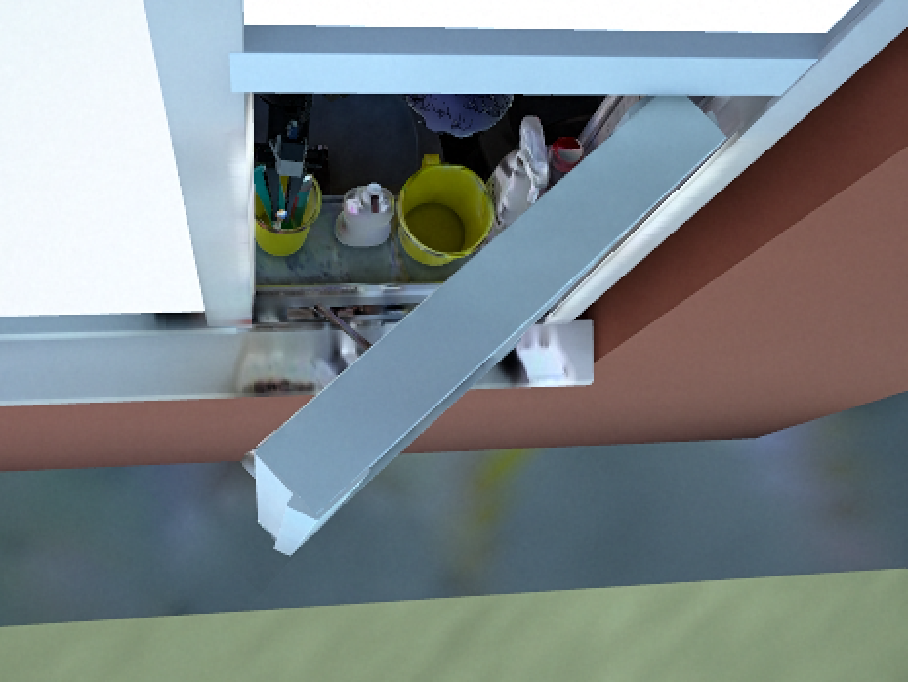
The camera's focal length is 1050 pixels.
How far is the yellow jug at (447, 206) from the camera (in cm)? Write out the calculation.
Real span ≈ 16.3 cm
Edges: (420, 261), (467, 168)
Span in the image = √((467 − 420)² + (261 − 168)²) = 104 px
Distance from the camera = focal length × real span / span in the image = 1050 × 16.3 / 104 = 164.6 cm
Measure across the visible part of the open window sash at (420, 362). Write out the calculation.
Real span ≈ 55.5 cm
Edges: (257, 515), (696, 106)
Span in the image = √((696 − 257)² + (515 − 106)²) = 600 px
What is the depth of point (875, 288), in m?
1.331
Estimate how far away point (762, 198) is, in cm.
112.1
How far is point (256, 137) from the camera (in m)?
2.013
